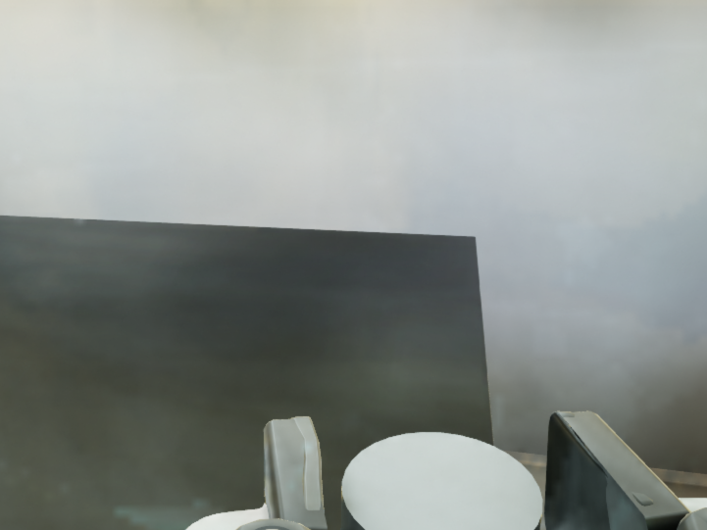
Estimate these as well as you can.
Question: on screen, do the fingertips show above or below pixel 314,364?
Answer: Below

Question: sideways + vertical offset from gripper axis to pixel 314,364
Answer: Right: 0.5 inches, down: 4.6 inches

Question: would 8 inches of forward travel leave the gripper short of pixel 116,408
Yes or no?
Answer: Yes

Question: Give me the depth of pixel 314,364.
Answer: 22.0 inches

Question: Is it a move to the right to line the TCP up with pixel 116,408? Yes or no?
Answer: No

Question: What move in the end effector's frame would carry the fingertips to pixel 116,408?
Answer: Left: 3.5 inches, down: 5.0 inches, forward: 13.4 inches

